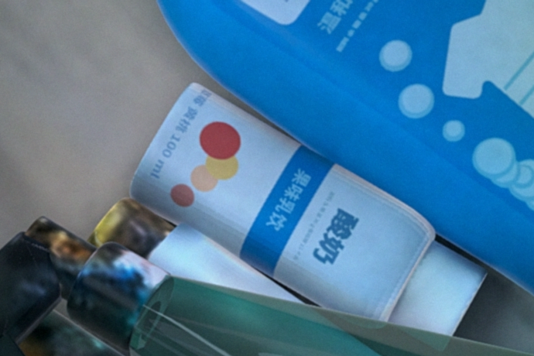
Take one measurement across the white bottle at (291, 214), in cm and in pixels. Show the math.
Real size: about 10.4 cm
Endpoints: (155, 136), (407, 282)
Apparent size = sqrt((407 - 155)^2 + (282 - 136)^2) = 291 px
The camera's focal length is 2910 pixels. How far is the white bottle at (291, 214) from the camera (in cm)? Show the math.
Distance from the camera = focal length * real size / apparent size = 2910 * 10.4 / 291 = 104.0 cm
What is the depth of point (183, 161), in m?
1.03
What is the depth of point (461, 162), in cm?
102.4
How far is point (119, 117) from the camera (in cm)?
108.6
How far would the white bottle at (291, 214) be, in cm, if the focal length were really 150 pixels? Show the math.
Distance from the camera = focal length * real size / apparent size = 150 * 10.4 / 291 = 5.4 cm
